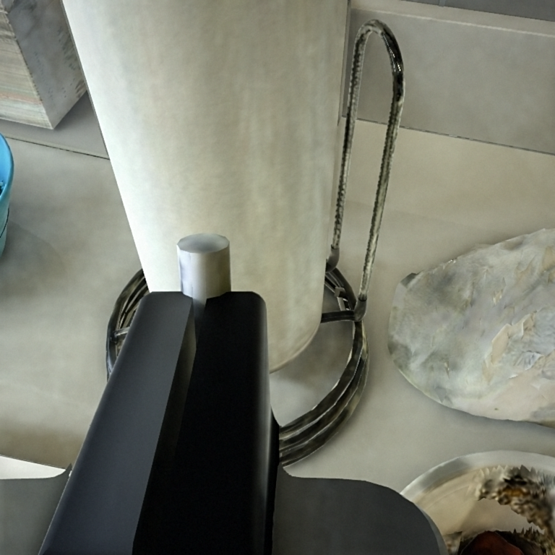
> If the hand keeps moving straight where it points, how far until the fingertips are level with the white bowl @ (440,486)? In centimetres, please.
Roughly 15.1 cm
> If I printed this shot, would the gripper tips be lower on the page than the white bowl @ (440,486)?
No
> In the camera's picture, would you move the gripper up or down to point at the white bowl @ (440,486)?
Down
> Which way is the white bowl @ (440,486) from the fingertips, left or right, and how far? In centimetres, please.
Right by 8.5 cm
